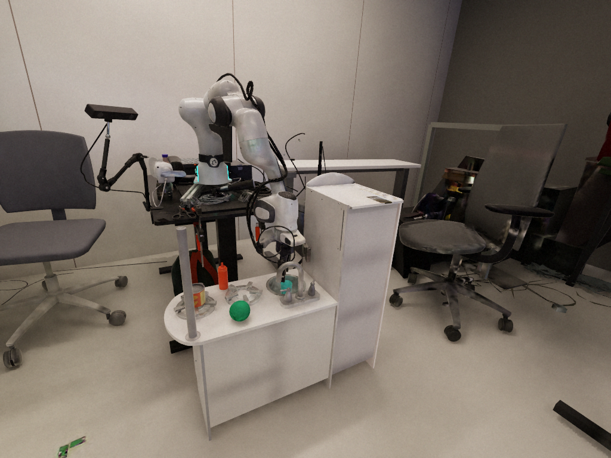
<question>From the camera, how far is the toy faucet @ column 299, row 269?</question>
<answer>1.03m</answer>
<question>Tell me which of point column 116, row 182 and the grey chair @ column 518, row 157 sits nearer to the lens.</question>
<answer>the grey chair @ column 518, row 157</answer>
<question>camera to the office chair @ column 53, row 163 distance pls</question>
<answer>1.56m</answer>
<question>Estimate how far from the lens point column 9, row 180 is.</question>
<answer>1.49m</answer>
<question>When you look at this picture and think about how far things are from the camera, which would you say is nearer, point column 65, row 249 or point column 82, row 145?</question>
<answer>point column 65, row 249</answer>
